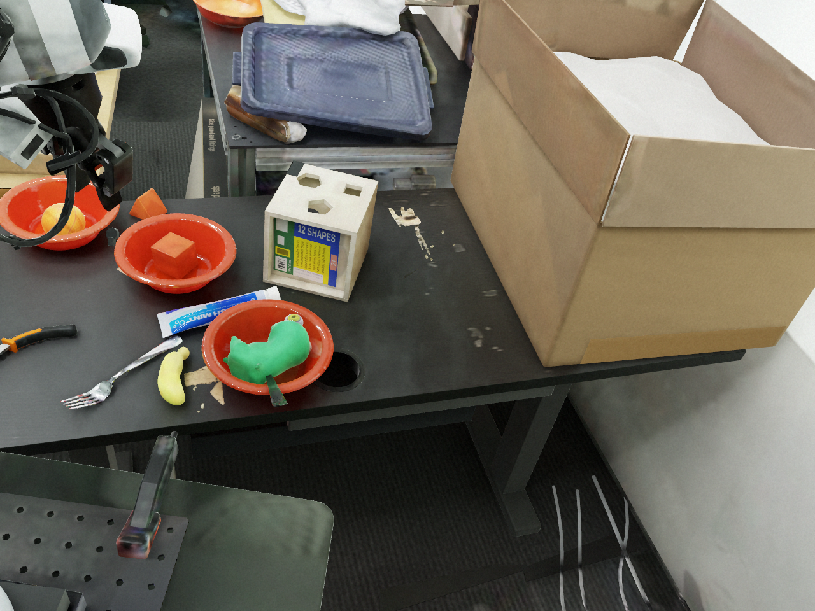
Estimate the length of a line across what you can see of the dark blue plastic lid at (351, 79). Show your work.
Physical size: about 38.0 cm
Edge pixels: (232, 69), (430, 87)
Size in the image = sqrt((430 - 232)^2 + (87 - 69)^2) = 199 px
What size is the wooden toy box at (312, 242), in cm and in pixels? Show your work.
Physical size: about 19.7 cm
Edge pixels: (301, 290), (331, 170)
Size in the image = sqrt((331 - 301)^2 + (290 - 170)^2) = 124 px
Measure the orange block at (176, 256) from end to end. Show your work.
Physical size: about 7.5 cm
Edge pixels: (152, 245), (196, 265)
Size in the image = sqrt((196 - 152)^2 + (265 - 245)^2) = 48 px
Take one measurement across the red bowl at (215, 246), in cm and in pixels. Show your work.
Physical size: about 17.6 cm
Edge pixels: (114, 253), (236, 253)
Size in the image = 236 - 114 = 122 px
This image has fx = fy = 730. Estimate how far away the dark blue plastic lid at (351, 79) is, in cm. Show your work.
Distance = focal length * physical size / size in the image = 730 * 38.0 / 199 = 139.4 cm
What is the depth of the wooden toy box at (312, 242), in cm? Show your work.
Distance = focal length * physical size / size in the image = 730 * 19.7 / 124 = 116.0 cm
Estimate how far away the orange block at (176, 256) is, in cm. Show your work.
Distance = focal length * physical size / size in the image = 730 * 7.5 / 48 = 114.1 cm
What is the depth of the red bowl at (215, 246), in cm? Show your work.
Distance = focal length * physical size / size in the image = 730 * 17.6 / 122 = 105.3 cm
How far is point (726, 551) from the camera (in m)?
1.482
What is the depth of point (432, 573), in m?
1.617
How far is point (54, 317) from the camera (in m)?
1.041
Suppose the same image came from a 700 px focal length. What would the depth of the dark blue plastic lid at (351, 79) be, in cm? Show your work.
Distance = focal length * physical size / size in the image = 700 * 38.0 / 199 = 133.7 cm
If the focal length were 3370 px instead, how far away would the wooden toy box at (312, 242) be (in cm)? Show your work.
Distance = focal length * physical size / size in the image = 3370 * 19.7 / 124 = 535.4 cm
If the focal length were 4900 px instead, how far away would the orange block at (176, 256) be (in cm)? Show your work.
Distance = focal length * physical size / size in the image = 4900 * 7.5 / 48 = 765.6 cm
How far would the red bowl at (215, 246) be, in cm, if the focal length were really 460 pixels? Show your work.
Distance = focal length * physical size / size in the image = 460 * 17.6 / 122 = 66.4 cm
